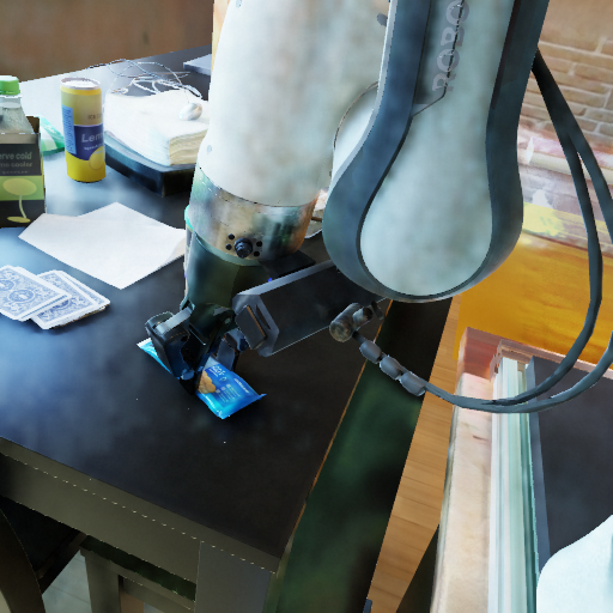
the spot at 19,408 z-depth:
46.1 centimetres
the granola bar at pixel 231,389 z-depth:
50.3 centimetres
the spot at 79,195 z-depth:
80.4 centimetres
